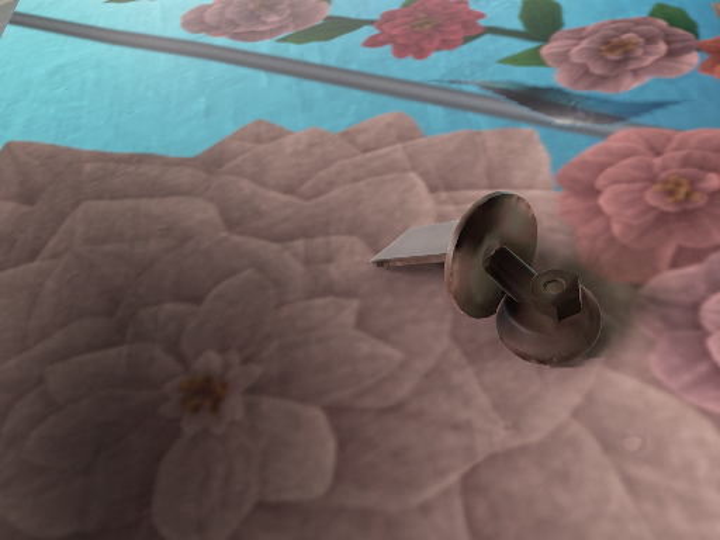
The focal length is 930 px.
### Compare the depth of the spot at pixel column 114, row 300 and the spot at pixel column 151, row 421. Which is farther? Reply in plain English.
Measured from the camera, the farther of the spot at pixel column 114, row 300 and the spot at pixel column 151, row 421 is the spot at pixel column 114, row 300.

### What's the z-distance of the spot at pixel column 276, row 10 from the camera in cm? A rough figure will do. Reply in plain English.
The distance between the lens and the spot at pixel column 276, row 10 is 34 cm.

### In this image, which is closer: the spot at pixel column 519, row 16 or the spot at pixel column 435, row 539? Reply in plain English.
Of the spot at pixel column 519, row 16 and the spot at pixel column 435, row 539, the one in front from the camera's view is the spot at pixel column 435, row 539.

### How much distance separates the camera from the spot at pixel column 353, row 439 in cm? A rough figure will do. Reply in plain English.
The spot at pixel column 353, row 439 is at a depth of 19 cm.

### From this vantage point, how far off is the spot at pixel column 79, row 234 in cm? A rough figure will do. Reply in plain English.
The distance between the lens and the spot at pixel column 79, row 234 is 27 cm.

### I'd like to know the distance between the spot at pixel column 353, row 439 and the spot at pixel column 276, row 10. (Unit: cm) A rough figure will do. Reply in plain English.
Straight-line distance, the spot at pixel column 353, row 439 to the spot at pixel column 276, row 10: 20 cm.

